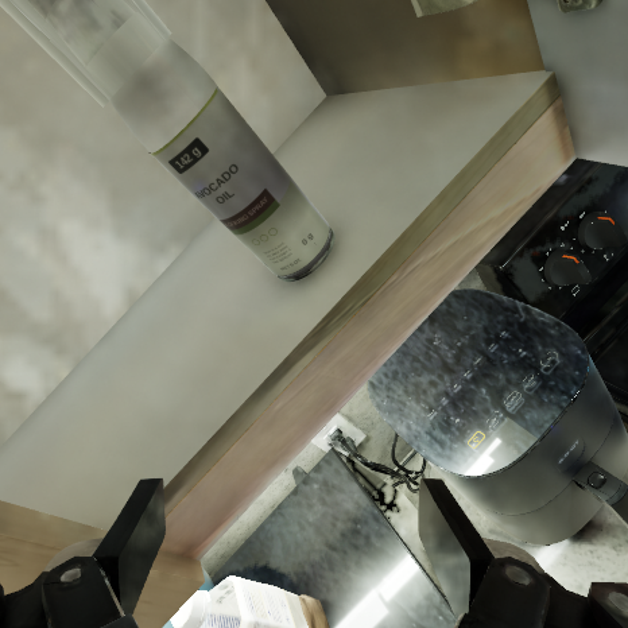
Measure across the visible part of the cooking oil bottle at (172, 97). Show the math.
Actual span ≈ 5.1 cm
Edge pixels: (134, 136), (203, 67)
Span in the image = √((203 - 134)² + (136 - 67)²) = 98 px
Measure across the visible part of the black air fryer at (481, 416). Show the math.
Actual span ≈ 24.7 cm
Edge pixels: (434, 467), (568, 326)
Span in the image = √((568 - 434)² + (467 - 326)²) = 195 px
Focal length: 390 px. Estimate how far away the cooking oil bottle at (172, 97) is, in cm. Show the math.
Distance from the camera = focal length · actual span / span in the image = 390 · 5.1 / 98 = 20.3 cm
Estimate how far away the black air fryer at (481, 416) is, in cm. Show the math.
Distance from the camera = focal length · actual span / span in the image = 390 · 24.7 / 195 = 49.4 cm
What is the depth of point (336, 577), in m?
0.510
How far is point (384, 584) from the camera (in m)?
0.471
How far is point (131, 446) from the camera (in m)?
0.286
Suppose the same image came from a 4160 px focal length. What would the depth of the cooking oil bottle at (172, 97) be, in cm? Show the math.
Distance from the camera = focal length · actual span / span in the image = 4160 · 5.1 / 98 = 216.5 cm
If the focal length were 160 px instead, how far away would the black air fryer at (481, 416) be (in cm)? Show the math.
Distance from the camera = focal length · actual span / span in the image = 160 · 24.7 / 195 = 20.3 cm
